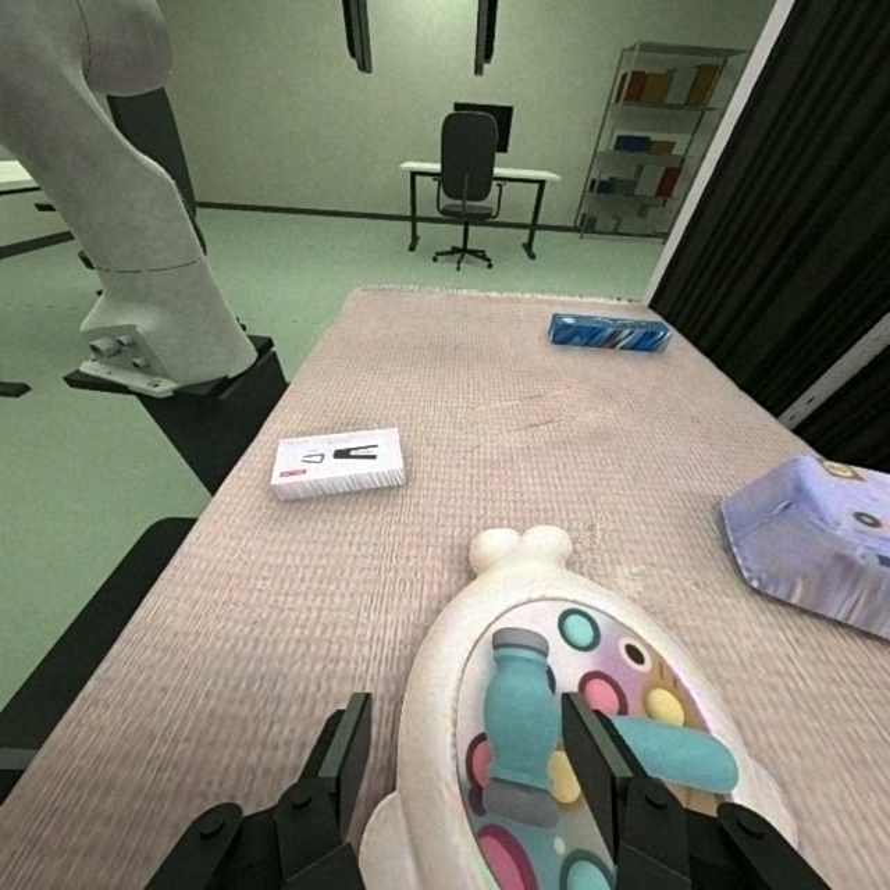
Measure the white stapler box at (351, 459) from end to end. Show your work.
Real span ~ 12.5 cm
Endpoints: (274, 471), (400, 453)
Apparent span = sqrt((400 - 274)**2 + (471 - 453)**2) = 127 px
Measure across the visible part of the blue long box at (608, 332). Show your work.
Real span ~ 21.6 cm
Endpoints: (549, 328), (671, 338)
Apparent span = sqrt((671 - 549)**2 + (338 - 328)**2) = 122 px
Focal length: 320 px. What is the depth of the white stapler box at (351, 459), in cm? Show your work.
Depth = focal length * real span / apparent span = 320 * 12.5 / 127 = 31.5 cm
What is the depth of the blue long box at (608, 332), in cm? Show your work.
Depth = focal length * real span / apparent span = 320 * 21.6 / 122 = 56.7 cm
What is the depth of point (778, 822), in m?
0.167
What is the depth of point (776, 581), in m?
0.258
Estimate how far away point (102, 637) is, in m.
0.705
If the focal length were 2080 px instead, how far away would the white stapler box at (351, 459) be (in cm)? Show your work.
Depth = focal length * real span / apparent span = 2080 * 12.5 / 127 = 204.7 cm
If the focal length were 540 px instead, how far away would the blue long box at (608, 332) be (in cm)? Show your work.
Depth = focal length * real span / apparent span = 540 * 21.6 / 122 = 95.6 cm
